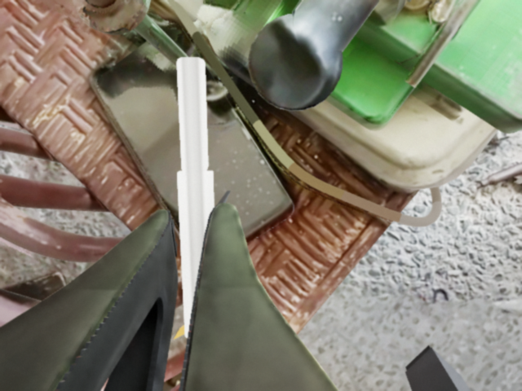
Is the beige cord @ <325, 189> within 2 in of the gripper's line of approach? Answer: No.
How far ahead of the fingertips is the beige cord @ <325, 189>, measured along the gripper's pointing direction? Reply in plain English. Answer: Still 5.9 in.
